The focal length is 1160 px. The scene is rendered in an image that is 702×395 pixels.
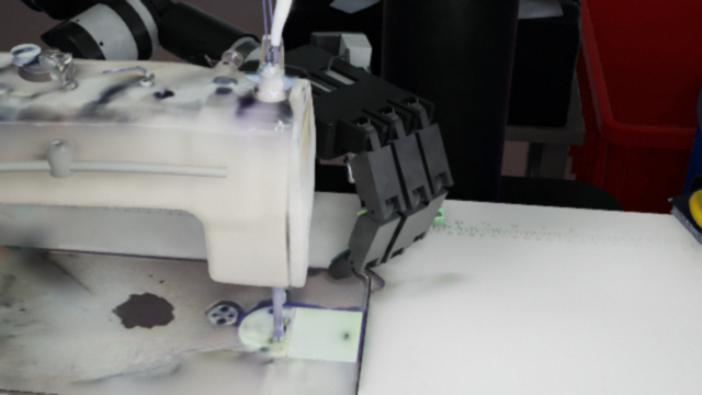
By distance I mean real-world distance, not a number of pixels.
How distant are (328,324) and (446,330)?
0.321ft

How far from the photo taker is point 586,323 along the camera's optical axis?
0.964 metres

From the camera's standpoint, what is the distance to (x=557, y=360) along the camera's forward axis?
925 mm

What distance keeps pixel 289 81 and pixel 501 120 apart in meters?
0.631

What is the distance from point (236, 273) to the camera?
87.5 centimetres

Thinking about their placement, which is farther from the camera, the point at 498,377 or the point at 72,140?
the point at 498,377

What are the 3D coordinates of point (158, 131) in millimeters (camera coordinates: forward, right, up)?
(798, -133, 46)

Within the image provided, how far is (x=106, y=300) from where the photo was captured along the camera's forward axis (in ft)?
3.201

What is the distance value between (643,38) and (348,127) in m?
1.846

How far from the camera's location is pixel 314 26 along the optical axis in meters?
1.745

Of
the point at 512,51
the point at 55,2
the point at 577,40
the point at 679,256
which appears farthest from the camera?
the point at 577,40

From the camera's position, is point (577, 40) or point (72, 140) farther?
point (577, 40)

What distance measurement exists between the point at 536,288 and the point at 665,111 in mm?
1817

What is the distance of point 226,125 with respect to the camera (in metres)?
0.788

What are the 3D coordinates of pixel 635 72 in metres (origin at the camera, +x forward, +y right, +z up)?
(2.658, 0.654, 0.286)

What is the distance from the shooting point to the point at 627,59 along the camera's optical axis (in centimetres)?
264.2

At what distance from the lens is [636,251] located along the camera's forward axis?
3.439ft
